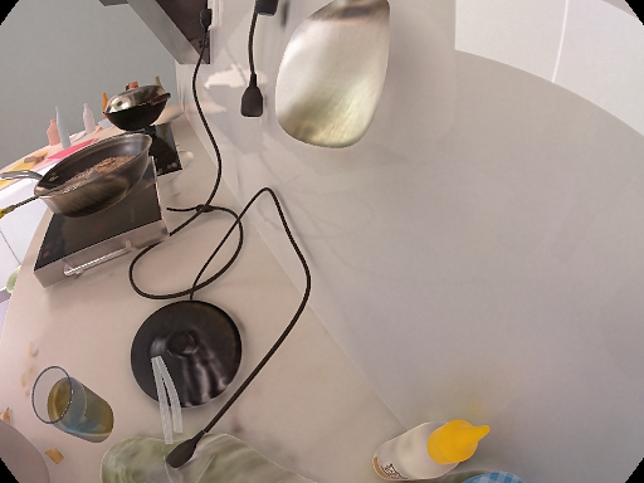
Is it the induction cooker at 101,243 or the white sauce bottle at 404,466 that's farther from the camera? The induction cooker.
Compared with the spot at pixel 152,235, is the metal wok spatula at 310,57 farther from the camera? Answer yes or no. No.
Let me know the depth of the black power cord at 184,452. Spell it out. Sixteen centimetres.
